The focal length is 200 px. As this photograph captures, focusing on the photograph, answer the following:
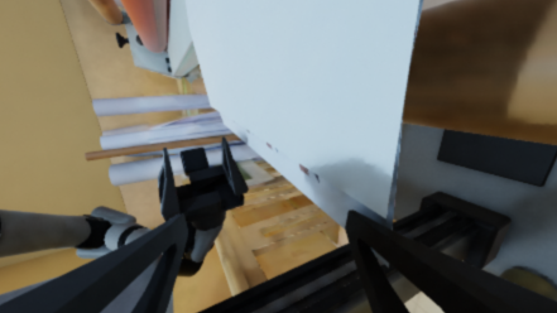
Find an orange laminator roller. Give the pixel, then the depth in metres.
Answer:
(150, 23), 0.633 metres

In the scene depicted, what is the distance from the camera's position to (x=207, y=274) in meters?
1.236

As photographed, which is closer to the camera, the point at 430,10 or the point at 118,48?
the point at 430,10

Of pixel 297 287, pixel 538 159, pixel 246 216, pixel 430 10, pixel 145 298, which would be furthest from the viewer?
pixel 246 216

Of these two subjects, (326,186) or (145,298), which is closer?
(145,298)

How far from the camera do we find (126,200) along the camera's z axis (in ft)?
4.943

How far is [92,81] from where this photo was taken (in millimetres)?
1229

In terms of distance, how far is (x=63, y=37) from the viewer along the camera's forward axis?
1113 mm

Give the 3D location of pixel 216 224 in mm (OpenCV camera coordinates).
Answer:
(-97, 105, 306)

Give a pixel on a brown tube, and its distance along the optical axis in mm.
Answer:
(115,17), 927 mm

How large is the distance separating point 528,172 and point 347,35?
668 mm

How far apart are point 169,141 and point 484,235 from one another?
151.0 cm

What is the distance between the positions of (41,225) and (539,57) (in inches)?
24.80

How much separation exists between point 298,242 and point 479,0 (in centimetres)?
155.6

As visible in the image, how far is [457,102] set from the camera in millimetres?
128

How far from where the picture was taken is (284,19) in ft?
0.313

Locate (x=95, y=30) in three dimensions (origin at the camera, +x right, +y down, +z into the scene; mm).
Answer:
(-1116, -757, 1175)

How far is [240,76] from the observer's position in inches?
6.73

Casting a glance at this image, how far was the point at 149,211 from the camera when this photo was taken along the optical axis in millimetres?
1611

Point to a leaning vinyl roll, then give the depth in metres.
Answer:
(173,105), 1.395 metres

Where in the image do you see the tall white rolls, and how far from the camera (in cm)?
(126, 176), 131.4 cm
